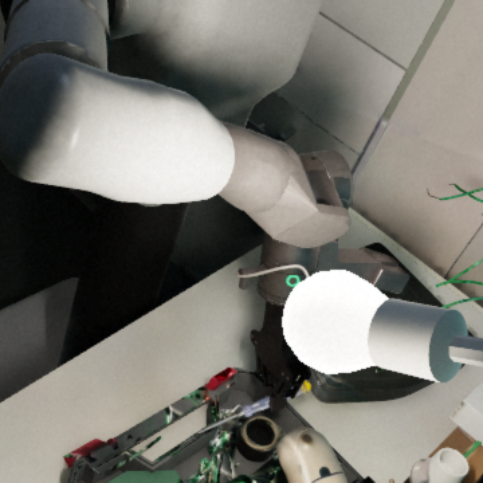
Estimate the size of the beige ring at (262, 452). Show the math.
Real span ≈ 5.4 cm
Edge pixels: (248, 456), (267, 417)
Span in pixels = √((267 − 248)² + (456 − 417)²) = 43 px
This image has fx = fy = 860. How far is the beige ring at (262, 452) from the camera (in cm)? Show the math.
Distance = focal length × real span ÷ span in pixels = 860 × 5.4 ÷ 43 = 108.0 cm
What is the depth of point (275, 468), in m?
0.976
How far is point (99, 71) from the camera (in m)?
0.589
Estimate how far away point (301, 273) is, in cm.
85.4
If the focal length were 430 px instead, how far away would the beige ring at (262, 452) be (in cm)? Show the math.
Distance = focal length × real span ÷ span in pixels = 430 × 5.4 ÷ 43 = 54.0 cm
